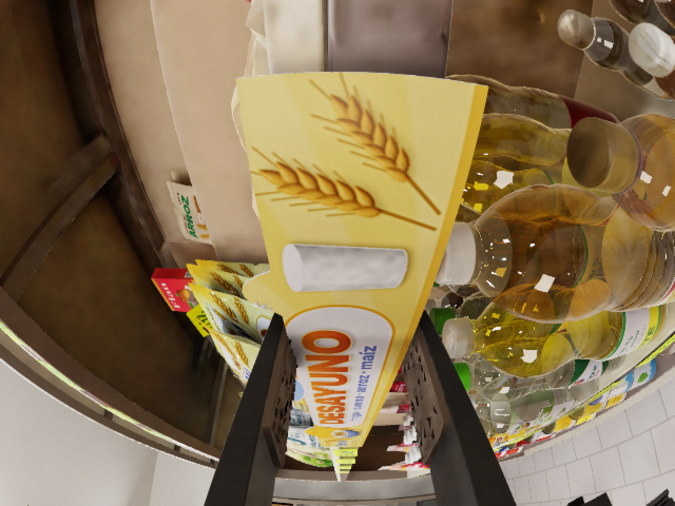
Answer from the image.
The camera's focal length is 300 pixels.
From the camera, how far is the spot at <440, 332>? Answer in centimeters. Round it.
Approx. 28 centimeters.
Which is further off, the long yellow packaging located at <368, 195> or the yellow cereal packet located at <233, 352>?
The yellow cereal packet.
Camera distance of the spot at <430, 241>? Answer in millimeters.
Approx. 63 millimeters.
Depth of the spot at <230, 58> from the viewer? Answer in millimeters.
Approx. 157 millimeters.
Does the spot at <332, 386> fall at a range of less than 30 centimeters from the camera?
Yes.
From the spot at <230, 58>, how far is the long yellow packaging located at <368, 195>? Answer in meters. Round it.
Approx. 0.17 meters.
